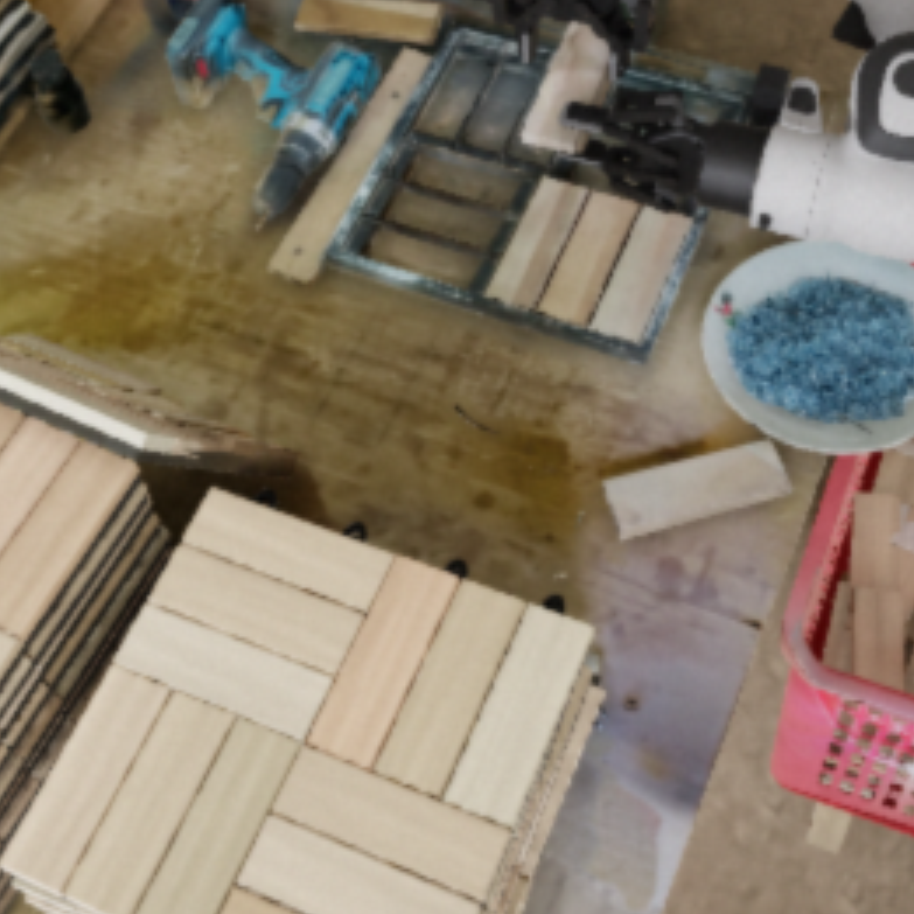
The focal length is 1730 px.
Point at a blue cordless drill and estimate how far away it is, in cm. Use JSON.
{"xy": [309, 134], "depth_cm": 163.6}
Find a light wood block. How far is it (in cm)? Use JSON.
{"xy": [565, 78], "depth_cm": 147.7}
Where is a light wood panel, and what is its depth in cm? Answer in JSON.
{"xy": [15, 681], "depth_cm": 116.7}
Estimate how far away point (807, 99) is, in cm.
142.1
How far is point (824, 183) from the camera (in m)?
1.365
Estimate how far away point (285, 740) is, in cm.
111.9
